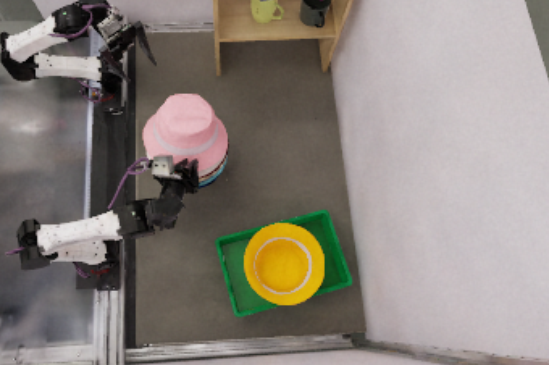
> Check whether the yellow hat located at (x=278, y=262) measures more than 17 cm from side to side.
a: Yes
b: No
a: Yes
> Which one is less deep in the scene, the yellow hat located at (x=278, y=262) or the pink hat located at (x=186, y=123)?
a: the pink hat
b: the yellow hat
a: the pink hat
